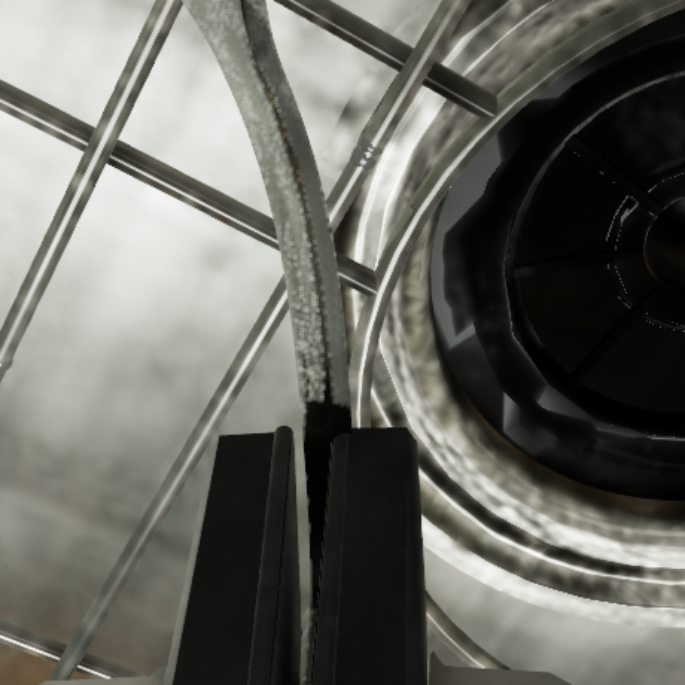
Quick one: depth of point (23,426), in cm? 20.9 cm
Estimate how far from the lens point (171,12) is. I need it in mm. 150 mm
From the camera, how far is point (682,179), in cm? 20.6 cm
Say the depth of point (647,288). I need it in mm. 216 mm
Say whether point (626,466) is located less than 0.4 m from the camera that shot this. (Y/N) Y
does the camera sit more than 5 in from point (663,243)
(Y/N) Y
